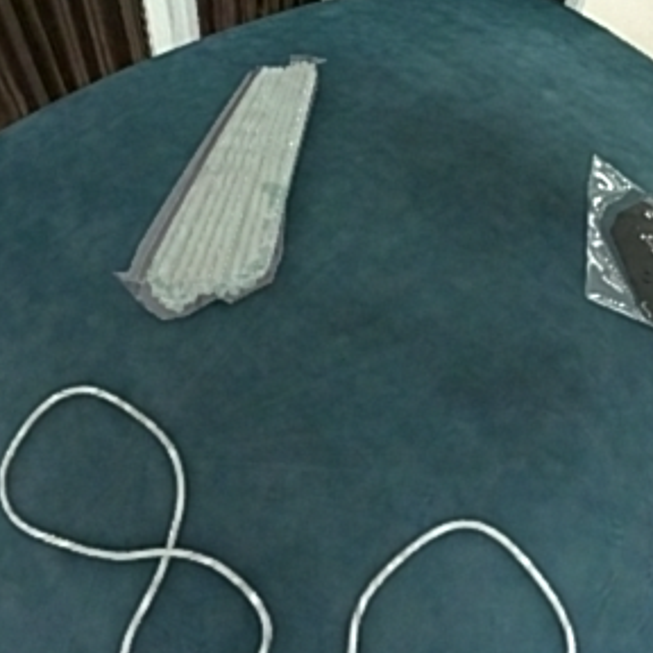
Please compute the straight-line distance between the clear plastic pack at (227, 261) and pixel (193, 533). Answer in cm. Just the number.
14
Can you tell me which is farther away, the clear plastic pack at (227, 261) or pixel (193, 533)?
clear plastic pack at (227, 261)
Pixel (406, 475) vs pixel (493, 352), which is nearer the lens?
pixel (406, 475)
Of pixel (189, 329) and pixel (438, 484), which lies nearer to the camera?
pixel (438, 484)
Estimate the distance that separates pixel (189, 329) and pixel (493, 352). Answer in cm. Just the number.
17
Estimate how far from the lens pixel (243, 409) is. Answer in cm. Just the number.
28
From this vantage point, how far off is pixel (166, 554)? Answer in cm. Just the number.
23
What is the Euclidean distance between pixel (243, 409) and pixel (438, 484)? Answer in cm. Just the number.
10
